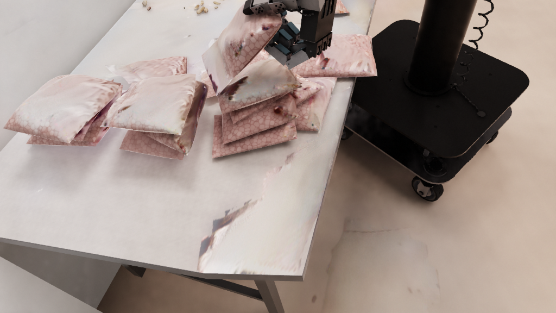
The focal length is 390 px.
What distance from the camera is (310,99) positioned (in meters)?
0.98

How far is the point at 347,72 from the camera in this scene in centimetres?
103.2

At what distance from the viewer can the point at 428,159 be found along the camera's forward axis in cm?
152.2

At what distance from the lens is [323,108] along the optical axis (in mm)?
977

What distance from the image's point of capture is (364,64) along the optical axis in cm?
103.3

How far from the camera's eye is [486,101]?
4.761ft

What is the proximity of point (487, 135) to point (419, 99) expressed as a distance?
13.46 inches

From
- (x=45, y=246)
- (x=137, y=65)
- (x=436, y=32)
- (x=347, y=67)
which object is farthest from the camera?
(x=436, y=32)

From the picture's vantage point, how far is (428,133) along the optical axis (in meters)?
1.39

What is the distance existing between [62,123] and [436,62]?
1.20 m

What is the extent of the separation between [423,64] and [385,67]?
22.1 centimetres

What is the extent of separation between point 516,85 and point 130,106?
4.600 feet

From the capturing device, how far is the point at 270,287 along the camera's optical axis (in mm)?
1134

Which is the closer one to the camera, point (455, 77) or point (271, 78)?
point (271, 78)

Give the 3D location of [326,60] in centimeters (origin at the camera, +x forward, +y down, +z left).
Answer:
(103.8, -25.8, -12.9)

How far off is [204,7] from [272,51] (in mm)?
616

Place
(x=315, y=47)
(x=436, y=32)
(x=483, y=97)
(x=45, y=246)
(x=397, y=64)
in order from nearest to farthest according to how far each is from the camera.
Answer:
1. (x=315, y=47)
2. (x=45, y=246)
3. (x=436, y=32)
4. (x=483, y=97)
5. (x=397, y=64)

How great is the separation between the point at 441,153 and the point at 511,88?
432 mm

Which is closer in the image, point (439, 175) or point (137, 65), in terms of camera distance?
point (137, 65)

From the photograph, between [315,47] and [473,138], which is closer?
[315,47]

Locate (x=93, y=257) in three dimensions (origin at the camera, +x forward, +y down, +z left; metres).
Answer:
(0.845, 0.221, 0.405)

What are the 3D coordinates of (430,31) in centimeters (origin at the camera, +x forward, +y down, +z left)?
(129.8, -42.1, -51.5)

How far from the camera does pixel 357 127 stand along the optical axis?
1663mm
